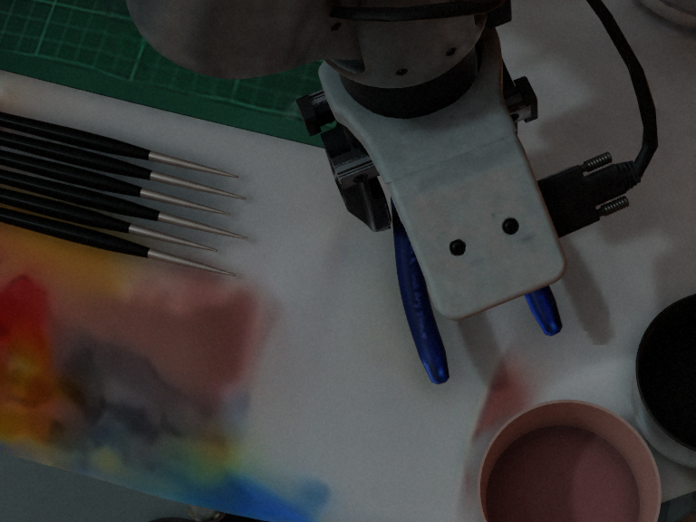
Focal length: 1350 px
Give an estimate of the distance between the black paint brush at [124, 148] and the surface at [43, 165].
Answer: 1.5 inches.
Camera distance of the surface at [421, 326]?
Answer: 22.2 inches.
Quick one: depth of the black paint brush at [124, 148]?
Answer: 24.7 inches.
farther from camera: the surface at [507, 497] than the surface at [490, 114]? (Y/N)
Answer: Y.
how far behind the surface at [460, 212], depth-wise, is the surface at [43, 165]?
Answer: 6.8 inches.
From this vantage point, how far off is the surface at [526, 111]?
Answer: 19.7 inches.
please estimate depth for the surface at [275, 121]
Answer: 24.8 inches.
